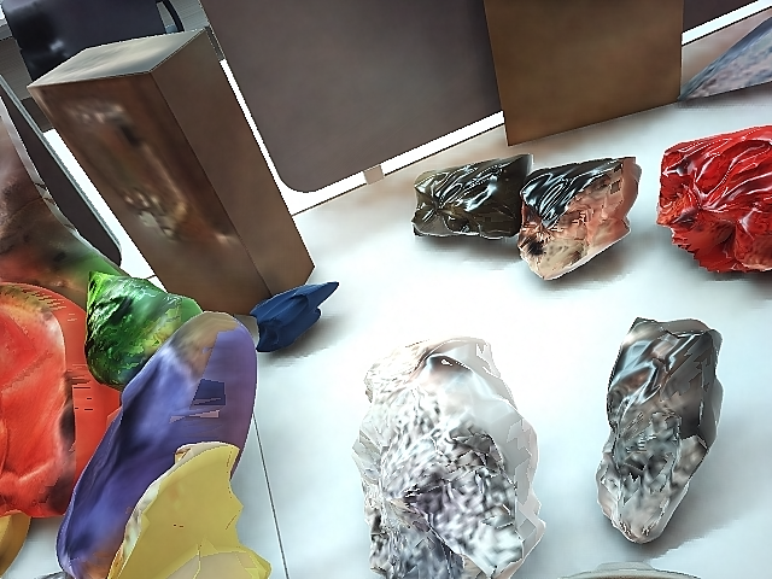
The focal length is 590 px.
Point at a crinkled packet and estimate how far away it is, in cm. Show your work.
Pixel: (574, 224)
Edge pixels: (521, 227), (629, 210)
Size in pixels = √((629 - 521)² + (227 - 210)²) = 109 px
Actual size ≈ 8.5 cm
Depth = focal length × actual size / size in pixels = 590 × 8.5 / 109 = 46.0 cm
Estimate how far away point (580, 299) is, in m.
0.469
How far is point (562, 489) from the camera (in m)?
0.357
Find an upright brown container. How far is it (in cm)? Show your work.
Pixel: (171, 134)
Edge pixels: (106, 44), (266, 299)
Size in pixels = √((266 - 106)² + (299 - 44)²) = 301 px
Actual size ≈ 24.2 cm
Depth = focal length × actual size / size in pixels = 590 × 24.2 / 301 = 47.4 cm
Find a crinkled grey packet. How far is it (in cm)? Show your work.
Pixel: (680, 385)
Edge pixels: (643, 542), (676, 319)
Size in pixels = √((676 - 643)² + (542 - 319)²) = 225 px
Actual size ≈ 12.0 cm
Depth = focal length × actual size / size in pixels = 590 × 12.0 / 225 = 31.5 cm
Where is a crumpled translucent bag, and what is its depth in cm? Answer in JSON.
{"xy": [462, 495], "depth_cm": 30.1}
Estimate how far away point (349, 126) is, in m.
0.649
